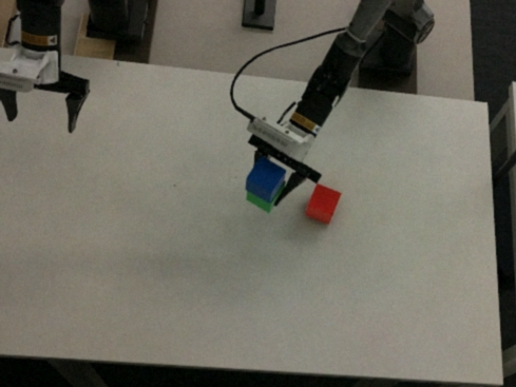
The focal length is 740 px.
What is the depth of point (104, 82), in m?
1.46
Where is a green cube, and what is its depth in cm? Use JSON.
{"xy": [267, 209], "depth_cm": 132.3}
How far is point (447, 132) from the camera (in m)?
1.54
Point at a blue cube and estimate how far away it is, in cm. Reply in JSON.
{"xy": [266, 171], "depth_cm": 125.6}
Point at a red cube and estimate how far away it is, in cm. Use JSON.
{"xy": [325, 202], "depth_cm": 138.0}
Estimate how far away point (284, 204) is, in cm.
142.0
